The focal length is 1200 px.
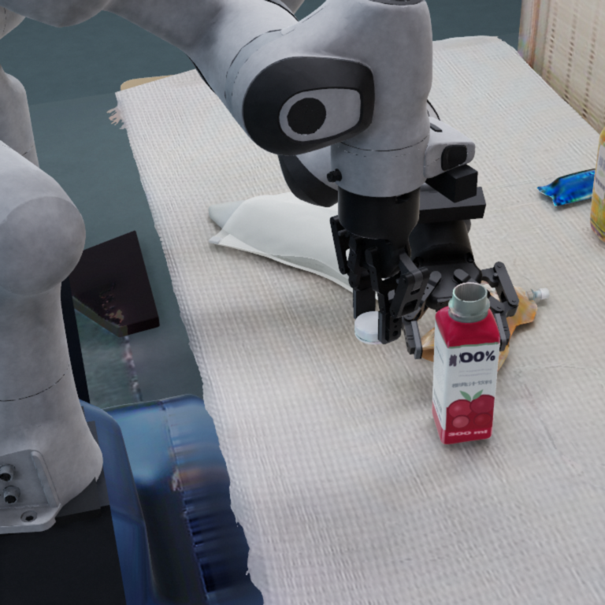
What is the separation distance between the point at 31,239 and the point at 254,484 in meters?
0.400

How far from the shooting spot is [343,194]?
1.080m

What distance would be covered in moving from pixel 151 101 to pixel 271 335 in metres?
0.711

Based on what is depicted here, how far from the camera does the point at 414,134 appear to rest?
103.1 cm

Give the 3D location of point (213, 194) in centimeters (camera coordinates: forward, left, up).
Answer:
(177.6, 13.2, 16.0)

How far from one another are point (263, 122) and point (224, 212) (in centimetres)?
72.6

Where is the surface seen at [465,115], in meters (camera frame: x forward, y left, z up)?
(1.964, -0.267, 0.305)

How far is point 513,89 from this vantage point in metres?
2.039

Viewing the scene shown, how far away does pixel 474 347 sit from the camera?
1.230 m

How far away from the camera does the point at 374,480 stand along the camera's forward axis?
126.7 cm

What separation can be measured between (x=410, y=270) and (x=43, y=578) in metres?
0.533

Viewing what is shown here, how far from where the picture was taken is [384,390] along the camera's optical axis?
4.558 ft

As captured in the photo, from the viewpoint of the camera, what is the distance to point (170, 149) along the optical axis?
74.67 inches

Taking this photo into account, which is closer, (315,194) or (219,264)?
(315,194)

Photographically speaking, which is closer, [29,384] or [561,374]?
[29,384]

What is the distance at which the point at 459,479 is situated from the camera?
1.264 m

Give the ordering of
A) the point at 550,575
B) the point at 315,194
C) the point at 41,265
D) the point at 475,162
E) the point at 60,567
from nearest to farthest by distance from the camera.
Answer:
the point at 41,265
the point at 550,575
the point at 60,567
the point at 315,194
the point at 475,162
